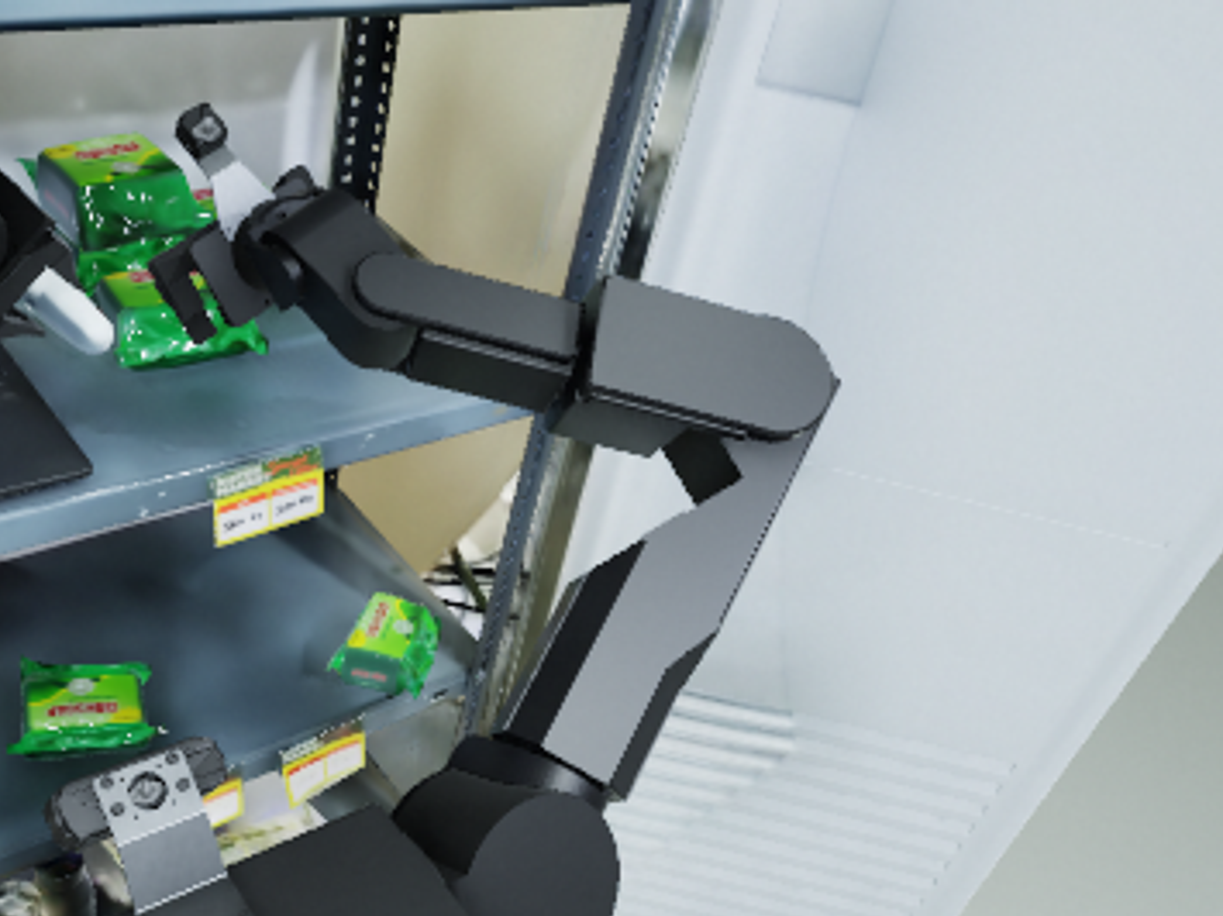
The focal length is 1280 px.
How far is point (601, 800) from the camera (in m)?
0.800
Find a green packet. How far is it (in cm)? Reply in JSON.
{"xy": [87, 198], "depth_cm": 107.5}
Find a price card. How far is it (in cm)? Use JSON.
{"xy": [287, 497], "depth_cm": 107.3}
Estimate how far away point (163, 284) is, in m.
0.894
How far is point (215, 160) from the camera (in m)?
0.876
